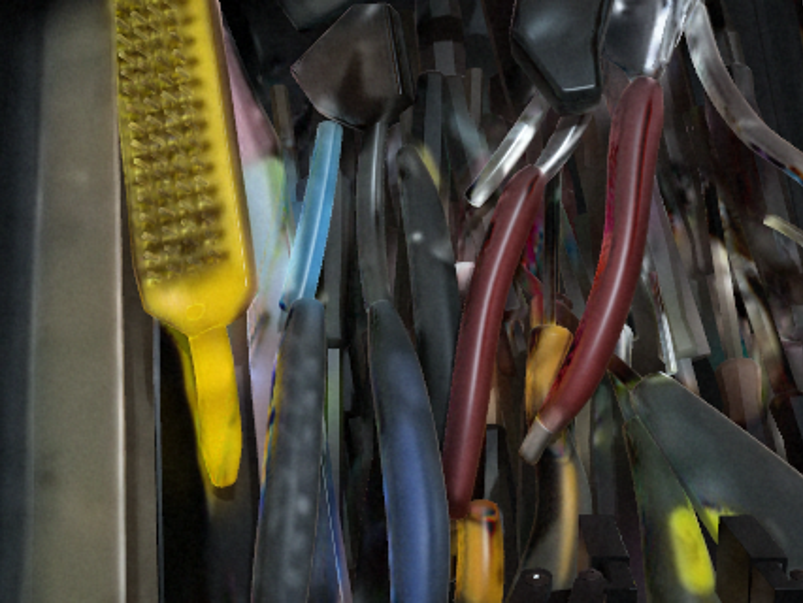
whats the distance gripper tips -> the curved grey handle at pixel (713, 74) About 0.164 metres
To aim at the yellow wire brush, where should the TCP go, across and up or down? 0.146 metres to the left and 0.065 metres up
quick one: wrist camera frame, up or down for the fingers to point at the red handled pliers at pixel (641, 110) Up
whats the distance gripper tips -> the yellow spotted screwdriver at pixel (681, 536) About 0.060 metres
Is the point at (647, 430) less than 0.05 metres from where the fingers end? (Y/N) N
